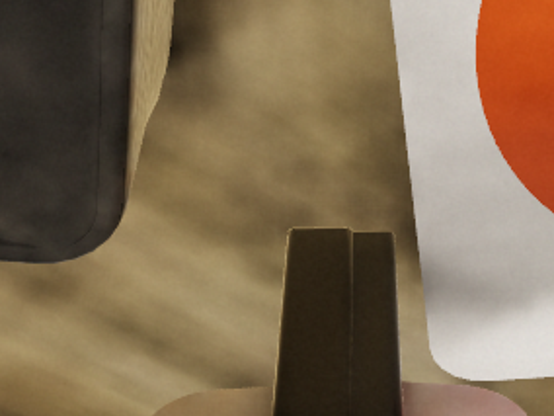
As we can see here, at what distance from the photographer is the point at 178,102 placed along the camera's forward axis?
0.14 m

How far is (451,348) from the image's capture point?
0.14m

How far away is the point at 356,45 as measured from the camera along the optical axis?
0.421 ft

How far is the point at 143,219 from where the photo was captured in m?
0.15

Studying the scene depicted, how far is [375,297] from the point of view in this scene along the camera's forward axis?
4.64 inches

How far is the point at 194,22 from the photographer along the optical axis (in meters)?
0.13

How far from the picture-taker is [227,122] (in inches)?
5.37

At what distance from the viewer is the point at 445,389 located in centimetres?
10.8

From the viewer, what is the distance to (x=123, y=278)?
0.508 ft
